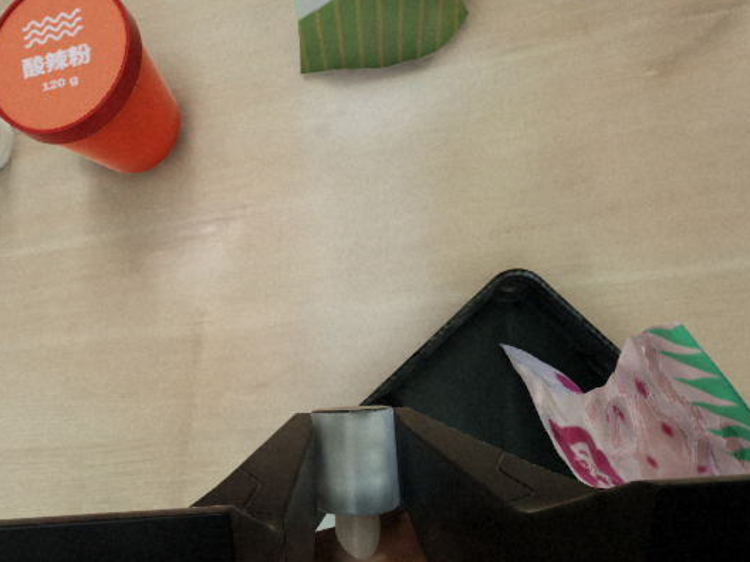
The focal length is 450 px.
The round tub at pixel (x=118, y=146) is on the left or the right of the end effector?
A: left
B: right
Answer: A
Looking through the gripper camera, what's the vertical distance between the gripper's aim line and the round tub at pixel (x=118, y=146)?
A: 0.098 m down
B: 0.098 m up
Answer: B
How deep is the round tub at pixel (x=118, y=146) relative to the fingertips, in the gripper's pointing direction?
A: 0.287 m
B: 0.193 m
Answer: A
